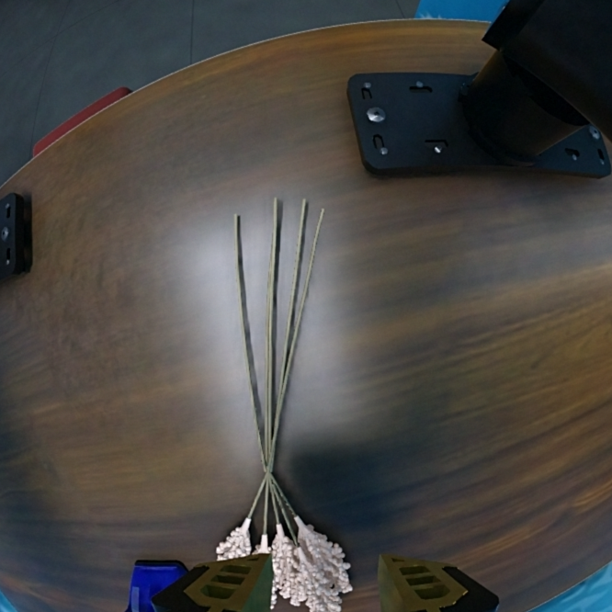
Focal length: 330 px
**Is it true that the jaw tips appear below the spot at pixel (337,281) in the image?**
yes

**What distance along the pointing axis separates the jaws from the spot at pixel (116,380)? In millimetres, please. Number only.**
74

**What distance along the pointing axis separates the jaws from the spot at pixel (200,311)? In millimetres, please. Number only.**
69

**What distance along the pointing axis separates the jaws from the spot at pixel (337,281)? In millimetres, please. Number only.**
68

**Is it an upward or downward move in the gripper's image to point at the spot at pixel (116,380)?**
up

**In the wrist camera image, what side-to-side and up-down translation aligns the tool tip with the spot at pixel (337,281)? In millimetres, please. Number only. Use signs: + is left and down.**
(-7, -135)

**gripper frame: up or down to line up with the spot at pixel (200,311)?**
up

